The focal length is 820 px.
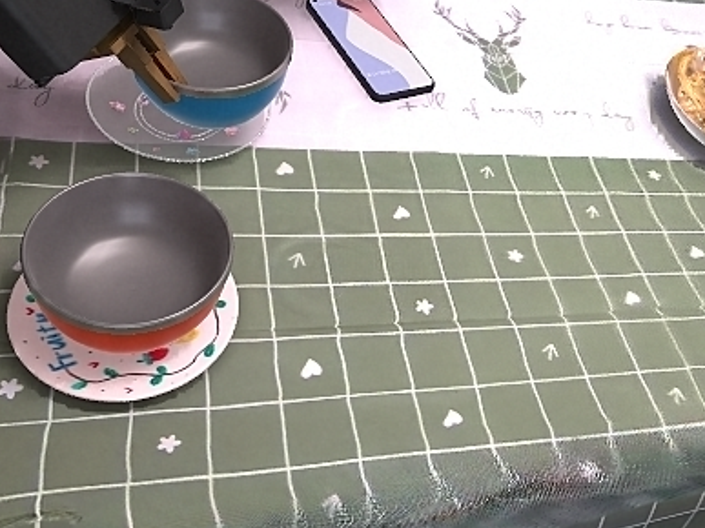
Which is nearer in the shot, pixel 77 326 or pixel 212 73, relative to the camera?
pixel 77 326

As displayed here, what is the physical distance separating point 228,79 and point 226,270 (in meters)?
0.213

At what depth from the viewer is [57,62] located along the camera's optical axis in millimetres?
520

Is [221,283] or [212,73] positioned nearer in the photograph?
[221,283]

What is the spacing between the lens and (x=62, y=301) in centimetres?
55.5

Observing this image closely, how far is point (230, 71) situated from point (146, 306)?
221mm

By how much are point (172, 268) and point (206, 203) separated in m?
0.054

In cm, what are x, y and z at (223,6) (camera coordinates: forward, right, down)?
(68.2, -10.5, -21.2)

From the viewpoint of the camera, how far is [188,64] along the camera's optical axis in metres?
0.684

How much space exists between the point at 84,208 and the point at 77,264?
0.038 meters

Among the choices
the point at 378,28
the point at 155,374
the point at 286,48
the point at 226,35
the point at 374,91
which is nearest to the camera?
the point at 155,374

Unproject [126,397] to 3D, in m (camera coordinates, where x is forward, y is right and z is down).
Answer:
(0.541, -0.137, 0.082)

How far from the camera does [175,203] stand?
1.925ft

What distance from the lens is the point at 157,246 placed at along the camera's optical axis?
597 millimetres

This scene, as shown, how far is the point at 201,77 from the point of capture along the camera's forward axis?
67.9 cm

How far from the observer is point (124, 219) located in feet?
1.946

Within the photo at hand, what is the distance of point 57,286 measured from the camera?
559mm
